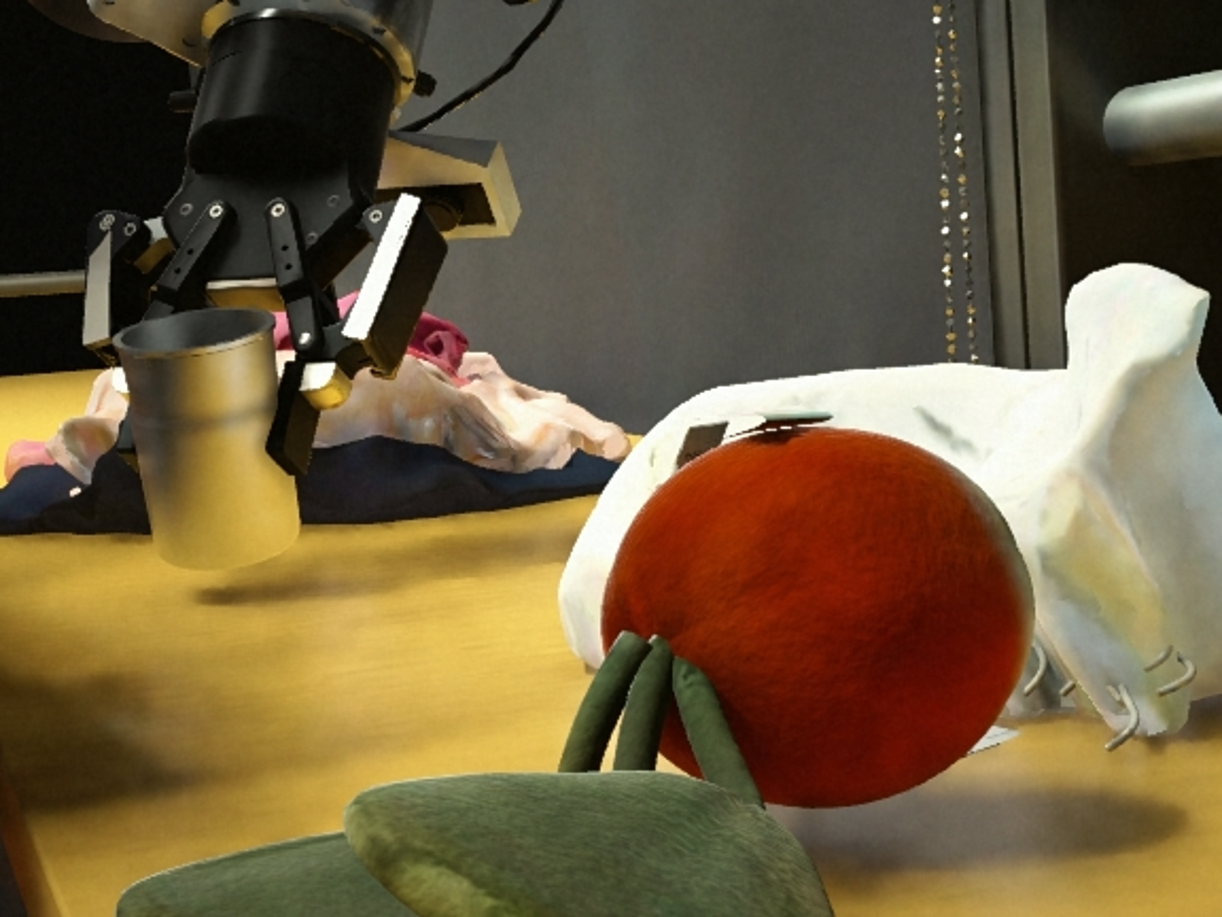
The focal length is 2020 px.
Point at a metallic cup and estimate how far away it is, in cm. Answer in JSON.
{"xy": [183, 417], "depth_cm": 70.0}
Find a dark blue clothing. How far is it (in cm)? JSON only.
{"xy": [397, 487], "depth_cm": 92.6}
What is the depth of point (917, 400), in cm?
53.8
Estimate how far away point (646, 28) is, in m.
1.369
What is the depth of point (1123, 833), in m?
0.363
